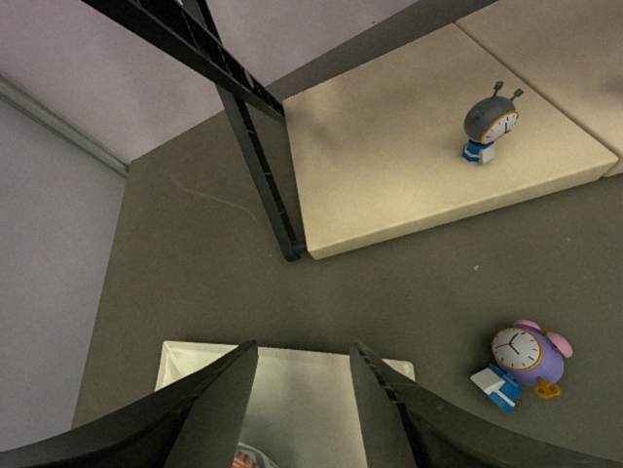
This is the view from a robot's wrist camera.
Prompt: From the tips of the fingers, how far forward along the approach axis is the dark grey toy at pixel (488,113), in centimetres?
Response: about 10.0 centimetres

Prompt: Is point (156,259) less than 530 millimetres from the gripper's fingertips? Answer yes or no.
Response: yes

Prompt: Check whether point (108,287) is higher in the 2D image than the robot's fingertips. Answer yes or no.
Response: yes

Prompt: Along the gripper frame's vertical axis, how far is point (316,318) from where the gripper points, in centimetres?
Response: down: 6.2 centimetres

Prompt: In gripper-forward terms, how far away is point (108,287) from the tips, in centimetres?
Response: about 15.5 centimetres

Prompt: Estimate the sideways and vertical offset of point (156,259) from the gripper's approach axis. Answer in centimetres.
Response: left: 19.8 centimetres, down: 7.9 centimetres

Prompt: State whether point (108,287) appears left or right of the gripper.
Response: left

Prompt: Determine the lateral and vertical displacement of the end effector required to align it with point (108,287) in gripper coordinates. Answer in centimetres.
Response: left: 26.6 centimetres, down: 11.4 centimetres

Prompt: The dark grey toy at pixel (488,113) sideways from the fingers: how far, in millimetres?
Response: right: 122 millimetres

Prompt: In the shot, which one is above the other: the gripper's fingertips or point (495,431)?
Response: the gripper's fingertips

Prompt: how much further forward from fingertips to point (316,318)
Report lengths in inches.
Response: about 2.4 inches

